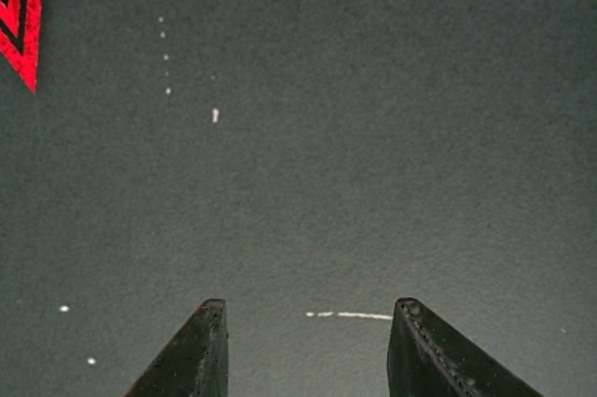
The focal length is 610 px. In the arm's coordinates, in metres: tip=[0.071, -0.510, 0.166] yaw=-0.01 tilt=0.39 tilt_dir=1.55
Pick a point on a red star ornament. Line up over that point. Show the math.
Red star ornament: pixel (33, 26)
Spot straight below the gripper: (281, 197)
Error right in the picture ≈ -0.096 m
Error up in the picture ≈ 0.066 m
Picture right, in the arm's axes = (cos(yaw), sin(yaw)) = (cos(-0.01), sin(-0.01)) = (1.000, -0.010)
Picture up, in the arm's axes = (-sin(yaw), cos(yaw)) = (0.010, 1.000)
Move = error right × picture right + error up × picture up = -0.096 × (1.000, -0.010) + 0.066 × (0.010, 1.000) = (-0.095, 0.067) m
Goal = tip + move = (0.071, -0.510) + (-0.095, 0.067) = (-0.024, -0.443) m
Length of the move = √((-0.095)² + 0.067²) = 0.116 m
Lined up before moving (within 0.02 m)? 0.116 ≥ 0.02, so no
